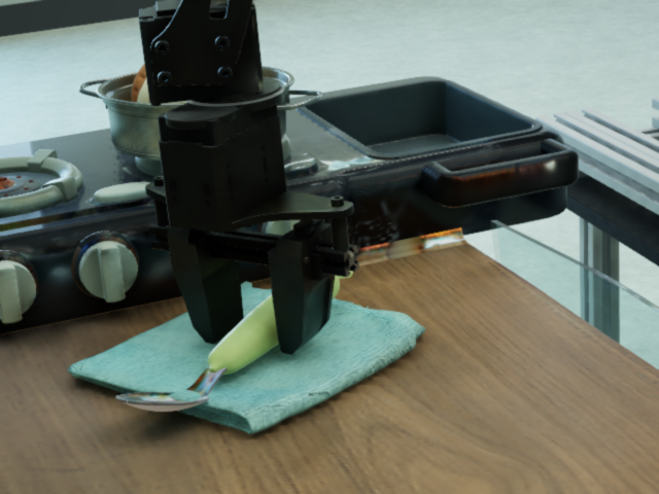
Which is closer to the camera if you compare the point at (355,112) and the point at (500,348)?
the point at (500,348)

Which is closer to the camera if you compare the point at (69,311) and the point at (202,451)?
the point at (202,451)

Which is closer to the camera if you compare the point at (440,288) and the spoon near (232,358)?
the spoon near (232,358)

